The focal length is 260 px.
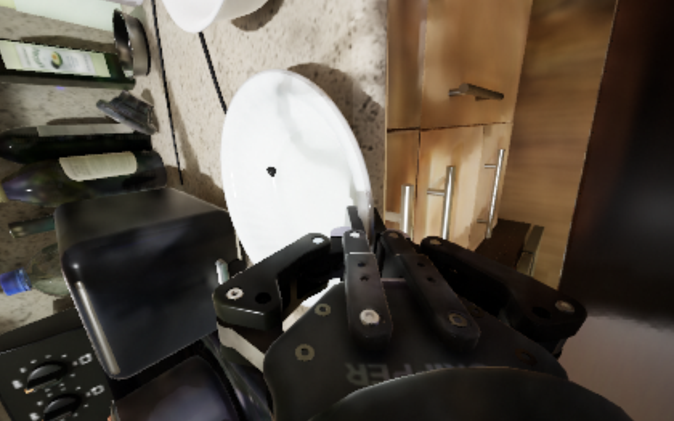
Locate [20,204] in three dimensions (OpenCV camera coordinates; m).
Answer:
(-0.600, -0.010, 0.435)

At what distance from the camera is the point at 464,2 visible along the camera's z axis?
355 millimetres

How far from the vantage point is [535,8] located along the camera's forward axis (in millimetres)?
745

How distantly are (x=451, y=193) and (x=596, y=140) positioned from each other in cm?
23.3

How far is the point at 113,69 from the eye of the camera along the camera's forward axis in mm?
457

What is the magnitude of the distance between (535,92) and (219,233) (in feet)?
3.07

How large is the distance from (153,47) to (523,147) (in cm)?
97.6

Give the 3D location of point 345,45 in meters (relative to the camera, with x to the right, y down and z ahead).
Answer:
(0.004, -0.113, 0.177)

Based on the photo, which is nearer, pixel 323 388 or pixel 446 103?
pixel 323 388

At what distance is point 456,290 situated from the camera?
128 millimetres

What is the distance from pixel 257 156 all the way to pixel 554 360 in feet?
0.79

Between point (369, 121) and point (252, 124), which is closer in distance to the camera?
point (369, 121)

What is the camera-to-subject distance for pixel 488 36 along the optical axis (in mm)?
455

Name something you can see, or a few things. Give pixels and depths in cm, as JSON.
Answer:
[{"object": "toaster", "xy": [150, 251], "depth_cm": 25.8}]

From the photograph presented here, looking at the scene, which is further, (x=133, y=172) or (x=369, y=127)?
(x=133, y=172)

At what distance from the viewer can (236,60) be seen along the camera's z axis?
0.26 metres

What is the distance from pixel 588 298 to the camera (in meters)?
0.14

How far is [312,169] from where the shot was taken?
22.1 cm
